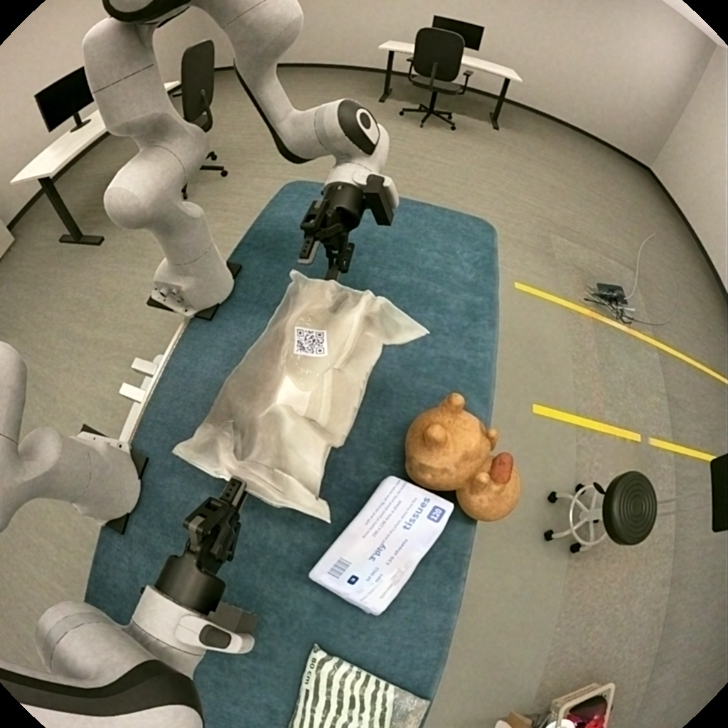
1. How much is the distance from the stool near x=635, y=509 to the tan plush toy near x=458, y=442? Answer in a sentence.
My estimate is 97.9 cm.
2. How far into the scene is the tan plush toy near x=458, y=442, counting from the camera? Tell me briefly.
Approximately 49.3 cm.
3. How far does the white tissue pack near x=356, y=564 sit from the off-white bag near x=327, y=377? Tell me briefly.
Just about 28.2 cm.
